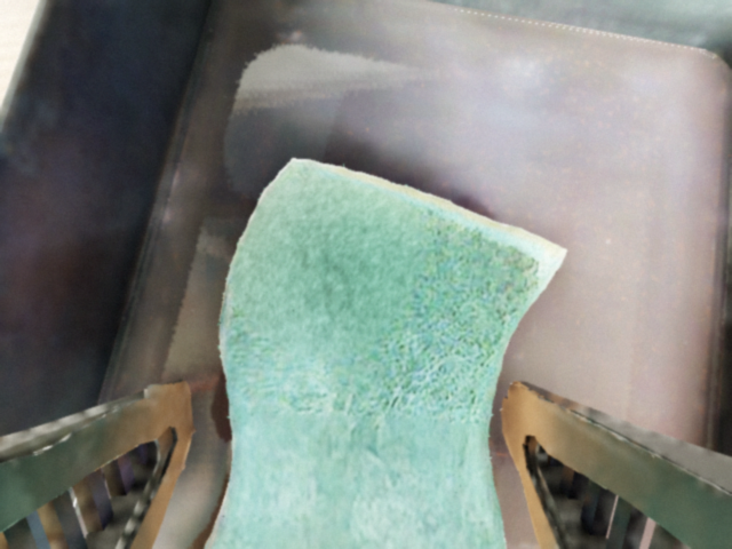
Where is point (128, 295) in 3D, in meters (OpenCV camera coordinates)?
(-0.069, 0.006, 0.099)

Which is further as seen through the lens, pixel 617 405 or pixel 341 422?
pixel 617 405

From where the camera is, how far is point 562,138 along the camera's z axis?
10.6cm

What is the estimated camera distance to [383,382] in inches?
2.78

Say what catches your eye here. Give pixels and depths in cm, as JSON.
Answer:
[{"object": "sponge", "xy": [421, 288], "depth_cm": 7.3}]

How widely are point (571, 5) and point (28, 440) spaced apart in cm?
16.2

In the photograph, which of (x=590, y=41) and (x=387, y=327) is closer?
(x=387, y=327)

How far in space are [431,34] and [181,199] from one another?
0.095m

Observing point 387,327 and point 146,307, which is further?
point 146,307

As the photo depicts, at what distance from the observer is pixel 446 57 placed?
0.361 feet

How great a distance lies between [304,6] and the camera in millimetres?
112

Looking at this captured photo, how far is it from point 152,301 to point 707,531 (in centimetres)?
11.9

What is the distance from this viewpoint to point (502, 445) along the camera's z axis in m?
0.095

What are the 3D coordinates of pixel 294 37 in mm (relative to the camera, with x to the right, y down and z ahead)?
(-23, -77, 111)

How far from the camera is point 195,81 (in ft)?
0.355

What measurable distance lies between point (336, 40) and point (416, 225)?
7.7 cm

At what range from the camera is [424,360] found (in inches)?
2.79

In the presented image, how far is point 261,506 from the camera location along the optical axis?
0.228ft
